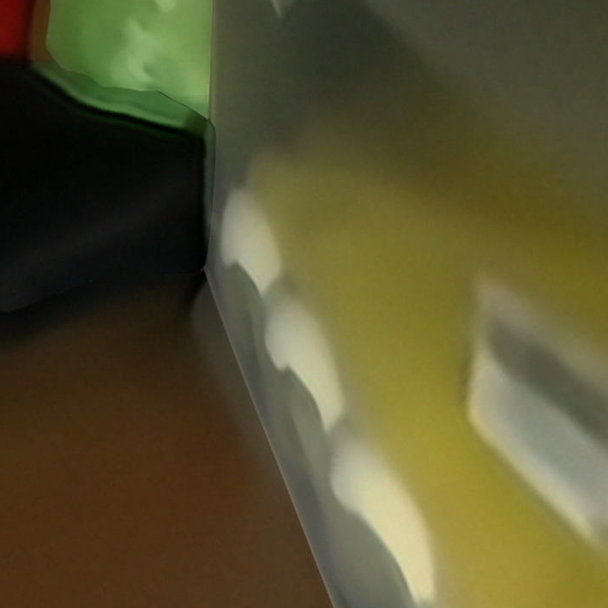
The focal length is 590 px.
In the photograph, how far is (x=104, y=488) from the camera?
0.601 feet

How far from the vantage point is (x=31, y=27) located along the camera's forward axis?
260 mm

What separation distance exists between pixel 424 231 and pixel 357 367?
46mm

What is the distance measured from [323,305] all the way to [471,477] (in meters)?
0.060

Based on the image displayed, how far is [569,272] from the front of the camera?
0.066 metres

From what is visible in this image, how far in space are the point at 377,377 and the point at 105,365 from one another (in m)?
0.125

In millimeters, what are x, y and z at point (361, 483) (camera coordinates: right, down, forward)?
(14, 43, 141)

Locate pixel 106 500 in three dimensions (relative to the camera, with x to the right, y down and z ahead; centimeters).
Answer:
(-6.1, 6.0, 18.1)

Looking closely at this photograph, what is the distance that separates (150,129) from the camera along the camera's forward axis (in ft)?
0.702

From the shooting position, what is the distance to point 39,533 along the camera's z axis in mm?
171

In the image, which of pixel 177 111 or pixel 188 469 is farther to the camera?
pixel 177 111

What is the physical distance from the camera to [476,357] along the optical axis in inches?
3.37

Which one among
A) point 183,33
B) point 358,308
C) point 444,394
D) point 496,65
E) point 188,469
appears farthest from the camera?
point 183,33

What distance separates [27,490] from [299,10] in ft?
0.507

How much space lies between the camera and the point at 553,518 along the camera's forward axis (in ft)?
0.252

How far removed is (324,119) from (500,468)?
75 mm

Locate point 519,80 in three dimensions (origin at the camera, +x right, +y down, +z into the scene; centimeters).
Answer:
(2.5, -2.6, 6.8)

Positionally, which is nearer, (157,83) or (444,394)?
(444,394)

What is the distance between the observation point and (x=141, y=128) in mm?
217

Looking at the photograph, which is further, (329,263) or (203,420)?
(203,420)

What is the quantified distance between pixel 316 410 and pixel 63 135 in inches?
5.89

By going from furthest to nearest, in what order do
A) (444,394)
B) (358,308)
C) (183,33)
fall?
(183,33) → (358,308) → (444,394)

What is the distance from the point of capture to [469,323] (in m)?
0.086
